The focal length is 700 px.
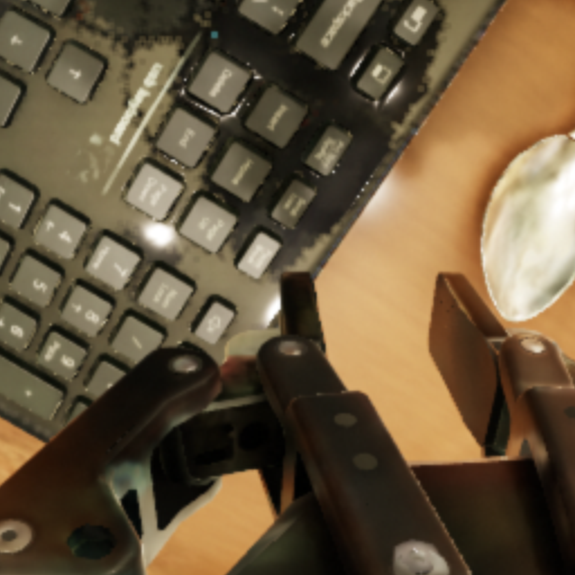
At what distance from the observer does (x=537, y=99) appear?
0.222 meters

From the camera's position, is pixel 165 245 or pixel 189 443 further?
pixel 165 245

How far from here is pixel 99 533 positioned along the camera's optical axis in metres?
0.079

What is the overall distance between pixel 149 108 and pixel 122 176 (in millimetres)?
22

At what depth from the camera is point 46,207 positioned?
209 millimetres

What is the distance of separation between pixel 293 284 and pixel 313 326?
0.068ft

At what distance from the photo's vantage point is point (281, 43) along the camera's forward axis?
19.2 centimetres

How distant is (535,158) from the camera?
0.224 metres

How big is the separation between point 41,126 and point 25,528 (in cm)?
15.2

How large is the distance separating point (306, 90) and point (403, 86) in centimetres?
2.8

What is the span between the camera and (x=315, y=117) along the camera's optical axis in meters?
0.199

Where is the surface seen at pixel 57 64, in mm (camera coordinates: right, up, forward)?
(-67, 66, 190)

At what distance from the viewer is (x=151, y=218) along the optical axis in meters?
0.209

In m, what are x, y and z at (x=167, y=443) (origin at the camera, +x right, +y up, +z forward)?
(-0.021, -0.027, 0.117)

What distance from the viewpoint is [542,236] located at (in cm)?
23.6
